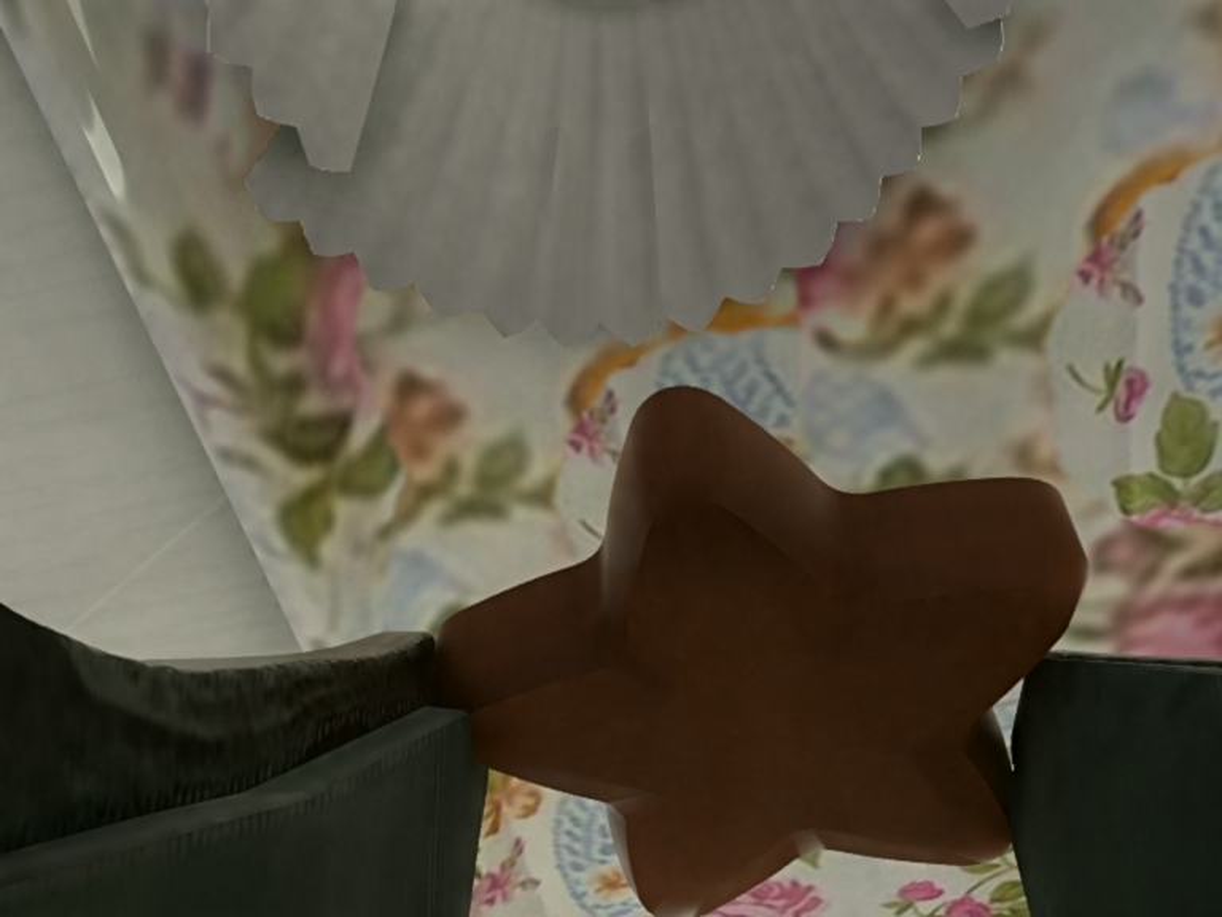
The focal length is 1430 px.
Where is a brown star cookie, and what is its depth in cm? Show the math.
Position in the image: (855, 693)
Opposite edges: (483, 600), (1005, 740)
Apparent size = sqrt((1005 - 483)^2 + (740 - 600)^2) = 540 px
True size ≈ 4.2 cm
Distance = focal length * true size / apparent size = 1430 * 4.2 / 540 = 11.1 cm
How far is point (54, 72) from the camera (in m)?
0.130
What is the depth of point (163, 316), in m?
0.146
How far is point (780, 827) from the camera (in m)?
0.112
